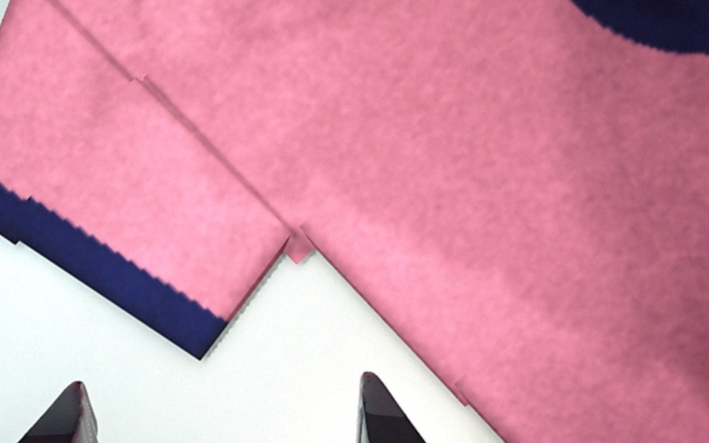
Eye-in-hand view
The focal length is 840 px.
Give me the depth of pixel [402, 133]. [centimeters]
Answer: 25.3 centimeters
Which object has the greater depth, pixel [33, 431] or pixel [70, 246]?
Answer: pixel [70, 246]
pixel [7, 19] further than 41 centimeters from cam
Answer: nope
